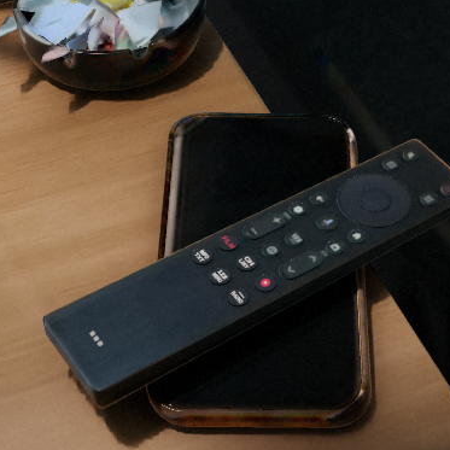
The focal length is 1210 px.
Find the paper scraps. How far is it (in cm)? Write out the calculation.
Pixel: (115, 24)
Opposite edges: (31, 18), (146, 1)
Span in the image = √((146 - 31)² + (18 - 1)²) = 116 px
Actual span ≈ 5.8 cm
Distance from the camera = focal length × actual span / span in the image = 1210 × 5.8 / 116 = 60.5 cm
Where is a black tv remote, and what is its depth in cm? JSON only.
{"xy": [364, 214], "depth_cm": 49.1}
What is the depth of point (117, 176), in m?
0.537
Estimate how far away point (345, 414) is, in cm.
44.6
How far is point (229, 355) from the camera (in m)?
0.462
